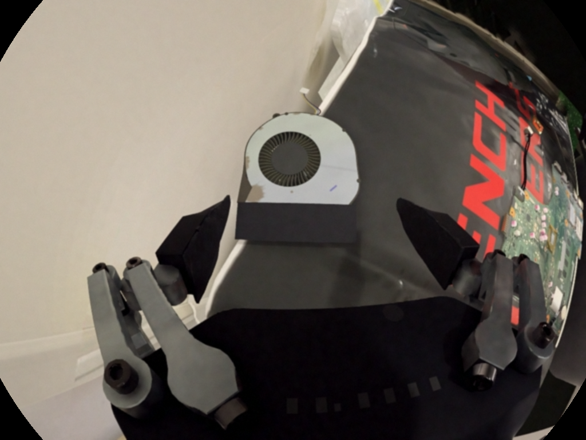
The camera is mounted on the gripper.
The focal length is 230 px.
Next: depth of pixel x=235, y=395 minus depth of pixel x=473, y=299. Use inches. -1.5 inches
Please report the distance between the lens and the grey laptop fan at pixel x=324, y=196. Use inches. 6.0 inches
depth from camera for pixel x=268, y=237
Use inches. 5.8 inches
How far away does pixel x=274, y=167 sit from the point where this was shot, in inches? 6.3 inches
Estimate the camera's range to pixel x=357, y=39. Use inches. 8.9 inches
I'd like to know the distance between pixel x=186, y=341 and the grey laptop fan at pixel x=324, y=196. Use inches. 5.2 inches
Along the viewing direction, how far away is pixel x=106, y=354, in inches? 1.0 inches
